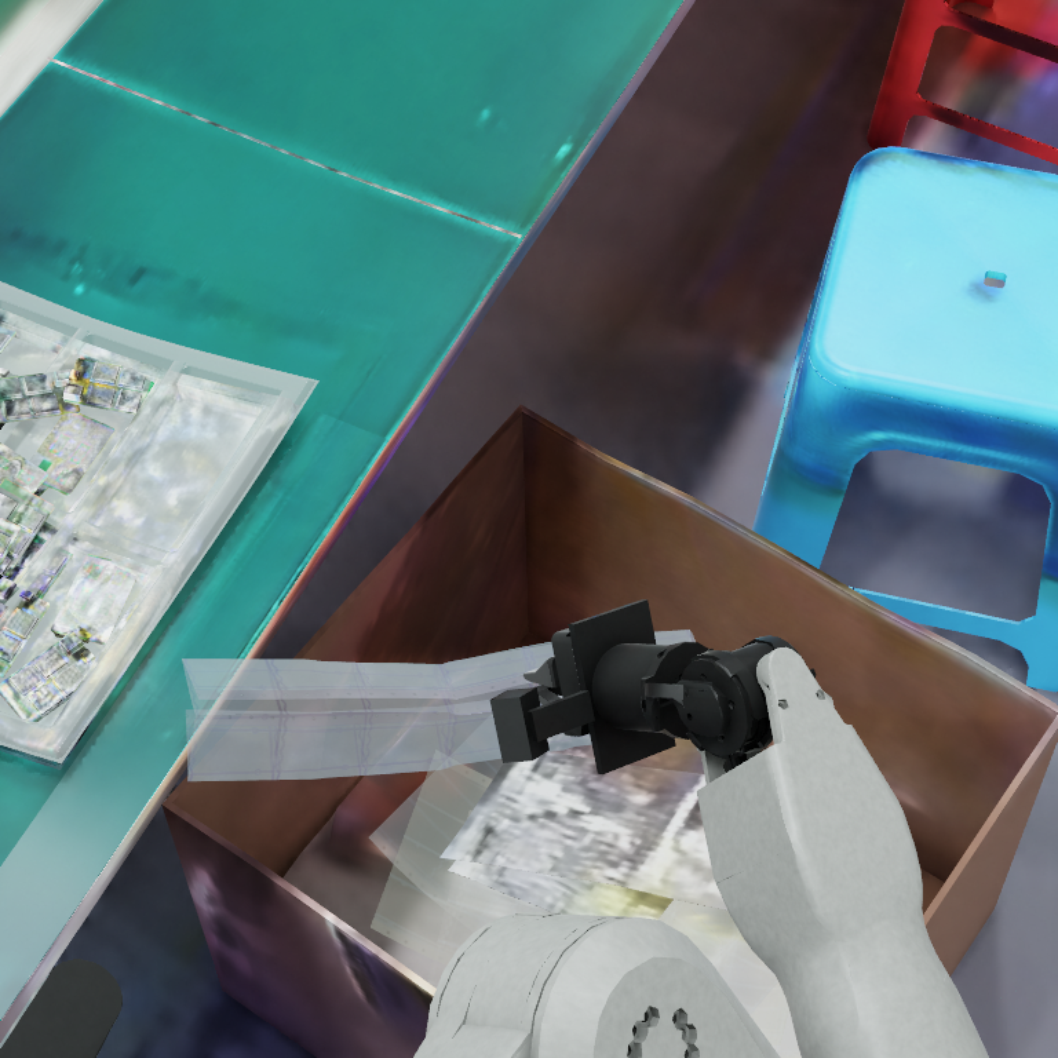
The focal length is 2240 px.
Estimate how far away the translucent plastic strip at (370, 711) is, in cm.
154.6
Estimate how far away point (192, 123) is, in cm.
182.3
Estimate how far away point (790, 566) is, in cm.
195.8
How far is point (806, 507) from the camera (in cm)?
219.9
